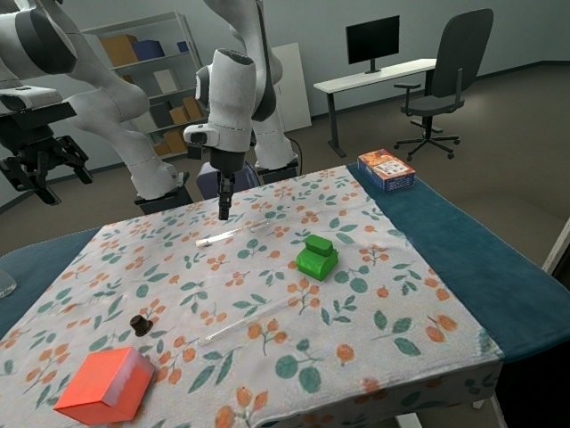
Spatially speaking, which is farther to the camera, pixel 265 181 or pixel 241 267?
pixel 265 181

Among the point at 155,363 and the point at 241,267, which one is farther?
the point at 241,267

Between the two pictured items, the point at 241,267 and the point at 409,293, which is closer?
the point at 409,293

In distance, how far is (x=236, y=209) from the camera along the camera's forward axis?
0.808 meters

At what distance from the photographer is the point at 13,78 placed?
1.496 feet

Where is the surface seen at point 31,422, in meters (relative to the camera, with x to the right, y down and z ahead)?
(-0.381, 0.316, 0.407)

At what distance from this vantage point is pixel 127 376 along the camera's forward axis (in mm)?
373

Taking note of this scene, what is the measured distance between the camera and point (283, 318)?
43.4 cm

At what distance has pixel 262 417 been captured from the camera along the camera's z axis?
0.324 meters

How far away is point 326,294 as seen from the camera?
0.455 metres

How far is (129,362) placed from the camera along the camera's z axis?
1.247 feet

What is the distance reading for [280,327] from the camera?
42.4 centimetres

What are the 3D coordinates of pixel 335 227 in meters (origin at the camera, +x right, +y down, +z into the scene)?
(0.132, 0.035, 0.611)

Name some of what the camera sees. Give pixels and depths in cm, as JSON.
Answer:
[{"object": "clear thin tube", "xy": [254, 317], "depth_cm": 44.2}, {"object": "green toy brick", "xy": [316, 249], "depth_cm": 48.8}, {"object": "orange red cube", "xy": [105, 399], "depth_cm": 33.7}, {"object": "glass tube", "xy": [250, 226], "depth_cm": 67.5}]

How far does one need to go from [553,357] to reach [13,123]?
105.7cm

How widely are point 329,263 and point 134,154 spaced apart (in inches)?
32.70

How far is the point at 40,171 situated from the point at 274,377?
1.827 ft

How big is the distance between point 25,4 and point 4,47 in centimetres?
11.4
